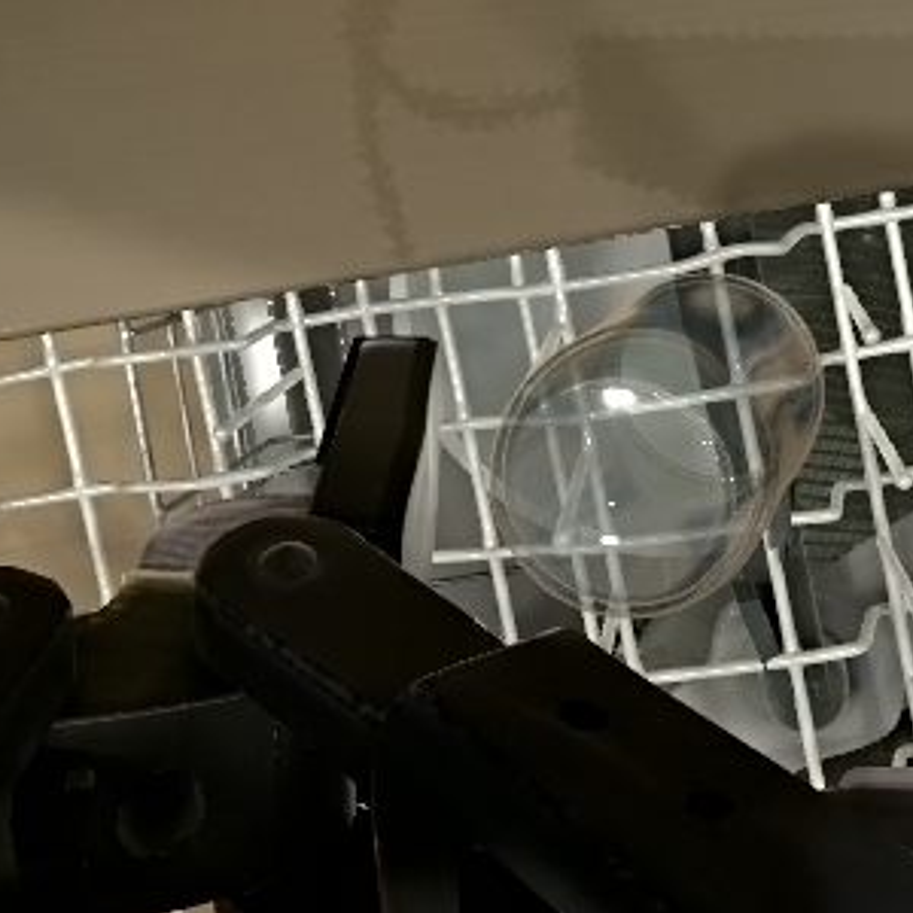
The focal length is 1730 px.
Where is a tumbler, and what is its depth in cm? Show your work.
Pixel: (701, 467)
Endpoints: (563, 343), (760, 541)
Size in pixels = sqrt((760 - 563)^2 + (541 - 343)^2) = 279 px
Real size: about 6.4 cm
Distance from the camera = focal length * real size / size in pixels = 1730 * 6.4 / 279 = 39.7 cm
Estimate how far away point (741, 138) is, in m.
0.21
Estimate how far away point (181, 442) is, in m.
1.16
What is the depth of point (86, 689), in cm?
10.8
